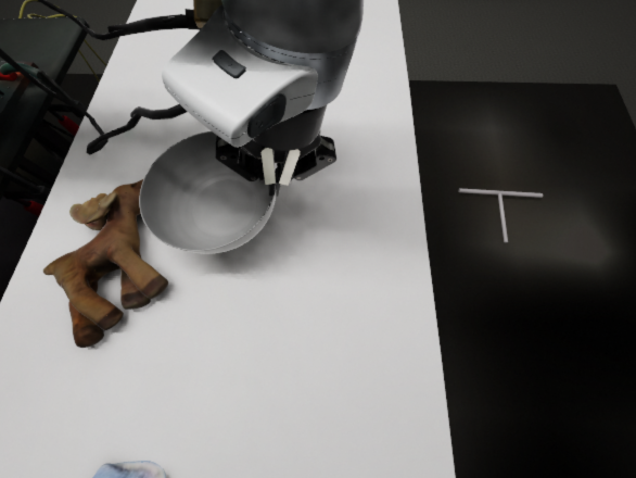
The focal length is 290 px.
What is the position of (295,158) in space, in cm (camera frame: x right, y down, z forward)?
(-2.3, -8.4, 29.3)

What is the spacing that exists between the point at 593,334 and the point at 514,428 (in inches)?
20.91

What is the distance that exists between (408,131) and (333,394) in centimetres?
40.7

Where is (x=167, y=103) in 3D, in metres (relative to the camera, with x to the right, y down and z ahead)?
(-0.278, -0.252, 0.527)

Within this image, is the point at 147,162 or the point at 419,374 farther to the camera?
the point at 147,162

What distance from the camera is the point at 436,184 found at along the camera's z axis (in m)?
1.540

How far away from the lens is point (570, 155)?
5.130ft

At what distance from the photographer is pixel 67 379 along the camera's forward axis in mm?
378

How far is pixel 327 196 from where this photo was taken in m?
0.448

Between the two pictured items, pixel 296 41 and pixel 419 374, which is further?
pixel 419 374

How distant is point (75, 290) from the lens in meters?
0.366

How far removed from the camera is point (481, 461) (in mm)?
1147

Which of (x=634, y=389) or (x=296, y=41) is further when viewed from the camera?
(x=634, y=389)

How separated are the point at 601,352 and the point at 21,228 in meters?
2.302

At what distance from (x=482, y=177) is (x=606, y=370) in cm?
96.2

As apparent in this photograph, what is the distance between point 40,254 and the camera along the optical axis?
0.436 m

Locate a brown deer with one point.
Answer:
(144, 286)

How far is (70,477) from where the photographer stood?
0.345 metres
